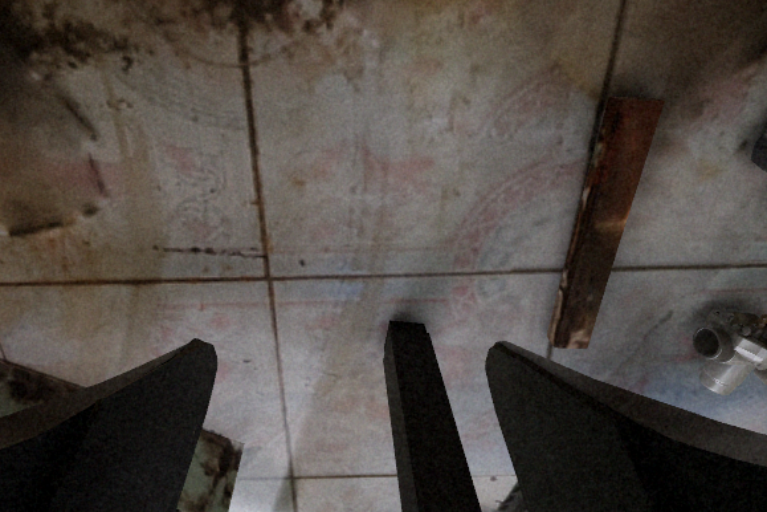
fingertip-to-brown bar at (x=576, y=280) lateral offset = Right by 221 millimeters.
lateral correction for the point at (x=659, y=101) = Right.
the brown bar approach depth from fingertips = 212 millimeters.
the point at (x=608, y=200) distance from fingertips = 347 millimeters.
